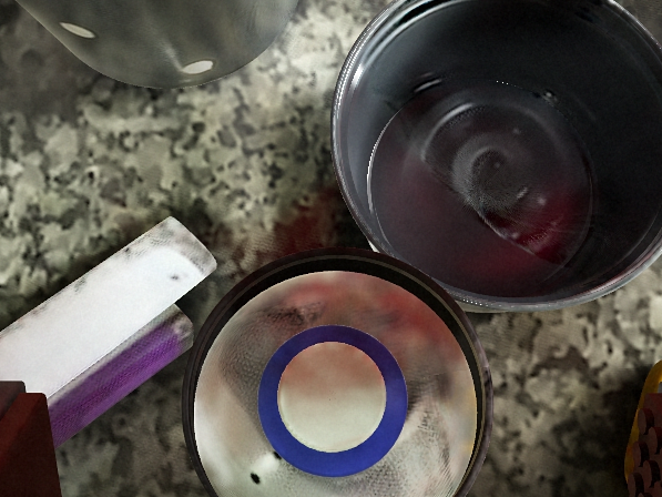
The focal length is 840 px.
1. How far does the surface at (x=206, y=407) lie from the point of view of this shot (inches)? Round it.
7
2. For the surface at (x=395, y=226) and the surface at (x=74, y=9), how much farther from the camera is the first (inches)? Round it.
3
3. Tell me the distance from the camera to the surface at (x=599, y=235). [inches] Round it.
14
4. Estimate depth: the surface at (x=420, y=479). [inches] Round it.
6
